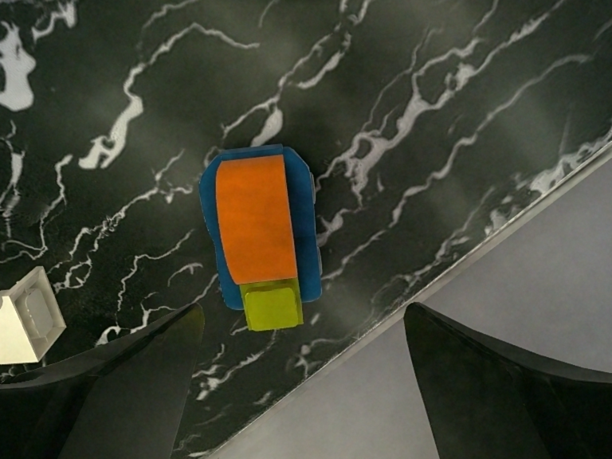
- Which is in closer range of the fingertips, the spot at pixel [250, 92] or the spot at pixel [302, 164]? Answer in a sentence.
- Among the spot at pixel [250, 92] and the spot at pixel [302, 164], the end effector's fingertips are closer to the spot at pixel [302, 164].
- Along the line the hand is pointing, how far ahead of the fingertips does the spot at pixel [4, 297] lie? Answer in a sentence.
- The fingertips would draw even with the spot at pixel [4, 297] after a forward move of 1.4 inches.
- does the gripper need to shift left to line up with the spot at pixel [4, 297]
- yes
